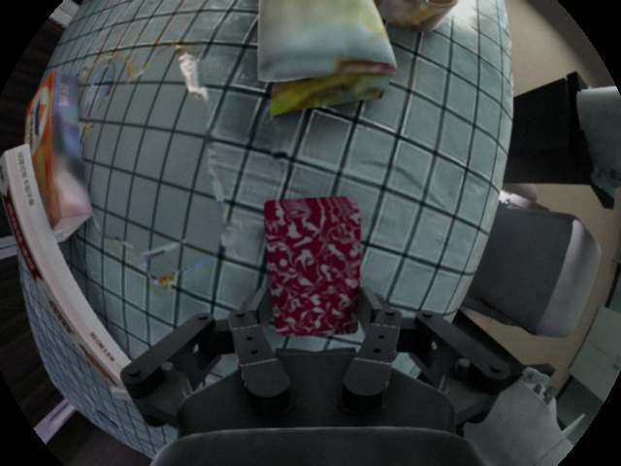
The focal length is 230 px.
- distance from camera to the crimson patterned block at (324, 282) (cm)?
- Maybe 14.6 cm.
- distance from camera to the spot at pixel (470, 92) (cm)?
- Maybe 16.8 cm.
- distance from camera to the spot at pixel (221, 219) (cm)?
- Maybe 18.9 cm.
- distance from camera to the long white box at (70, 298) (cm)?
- Maybe 14.9 cm.
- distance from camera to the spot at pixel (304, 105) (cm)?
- Maybe 15.7 cm.
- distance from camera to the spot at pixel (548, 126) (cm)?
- Maybe 21.1 cm.
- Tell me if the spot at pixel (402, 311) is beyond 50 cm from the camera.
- No.
